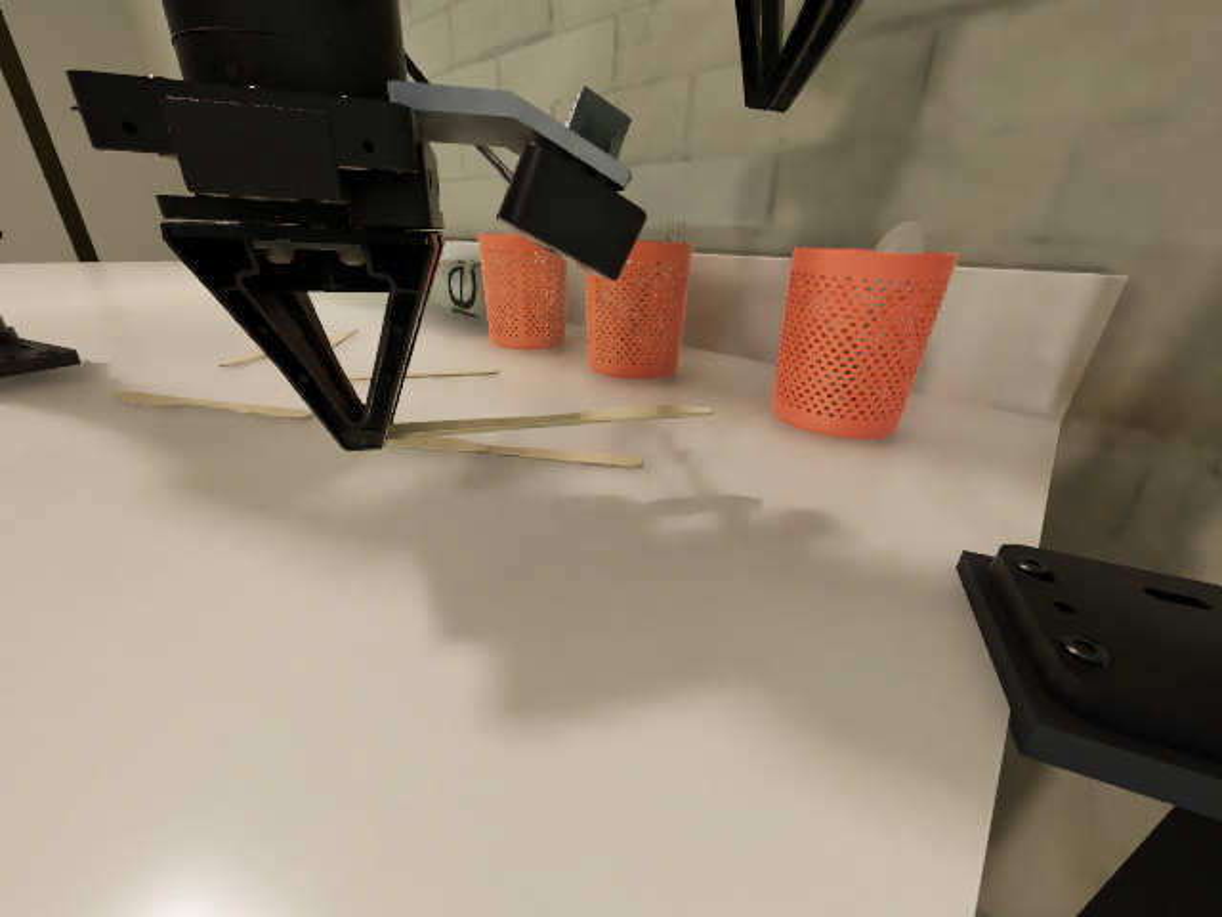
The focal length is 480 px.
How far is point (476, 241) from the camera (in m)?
0.79
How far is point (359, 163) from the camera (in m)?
0.11
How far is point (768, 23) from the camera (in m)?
0.27
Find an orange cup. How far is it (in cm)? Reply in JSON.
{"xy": [650, 253], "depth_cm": 37.0}
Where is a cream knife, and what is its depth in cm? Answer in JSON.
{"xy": [207, 405], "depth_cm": 31.9}
